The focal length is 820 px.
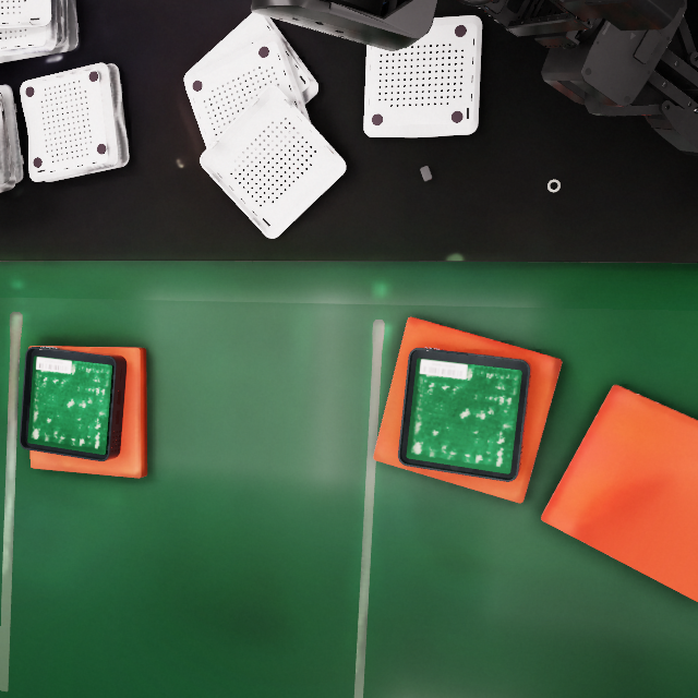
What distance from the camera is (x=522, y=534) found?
0.711 meters

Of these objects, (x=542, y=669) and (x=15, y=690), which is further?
(x=15, y=690)

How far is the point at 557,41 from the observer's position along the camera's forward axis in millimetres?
531

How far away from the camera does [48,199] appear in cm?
83.6

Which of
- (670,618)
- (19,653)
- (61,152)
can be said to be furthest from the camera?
(19,653)

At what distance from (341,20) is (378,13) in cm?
3.3

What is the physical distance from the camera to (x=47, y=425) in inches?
31.89

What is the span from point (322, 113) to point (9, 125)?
0.332 meters

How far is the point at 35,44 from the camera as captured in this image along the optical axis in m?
0.785

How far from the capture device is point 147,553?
2.674ft

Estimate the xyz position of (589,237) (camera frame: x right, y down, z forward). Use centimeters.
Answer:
(20.1, -9.4, 68.8)

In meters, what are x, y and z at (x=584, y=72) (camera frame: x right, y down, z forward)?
(0.150, -0.176, 0.524)

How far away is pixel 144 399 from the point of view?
80.6 centimetres

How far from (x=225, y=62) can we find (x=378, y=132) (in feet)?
0.524

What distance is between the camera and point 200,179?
78.8cm

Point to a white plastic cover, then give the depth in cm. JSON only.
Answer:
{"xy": [312, 178], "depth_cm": 74.5}

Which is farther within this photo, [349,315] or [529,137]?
[349,315]

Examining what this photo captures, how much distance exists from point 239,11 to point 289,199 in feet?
0.613
